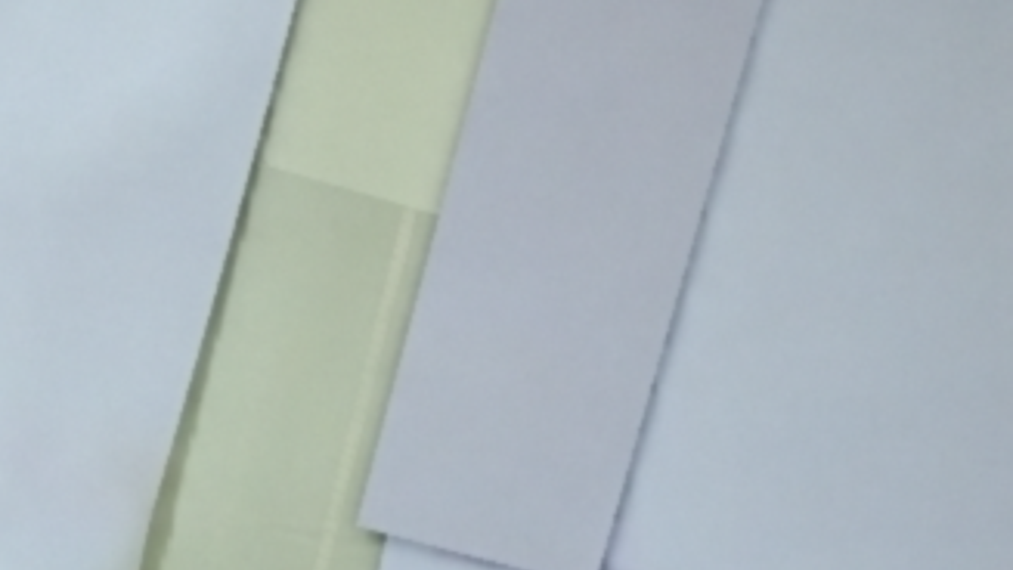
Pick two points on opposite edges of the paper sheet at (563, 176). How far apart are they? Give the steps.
Real size ≈ 16.4 cm
Opposite edges: (459, 148), (699, 213)
Size in the image = √((699 - 459)² + (213 - 148)²) = 249 px
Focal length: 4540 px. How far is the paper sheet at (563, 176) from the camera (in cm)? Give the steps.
Depth = focal length · real size / size in the image = 4540 · 16.4 / 249 = 299.0 cm
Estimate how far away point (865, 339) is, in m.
2.939
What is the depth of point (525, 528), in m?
3.025
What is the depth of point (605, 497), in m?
3.004
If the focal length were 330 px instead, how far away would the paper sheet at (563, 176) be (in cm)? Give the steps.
Depth = focal length · real size / size in the image = 330 · 16.4 / 249 = 21.7 cm
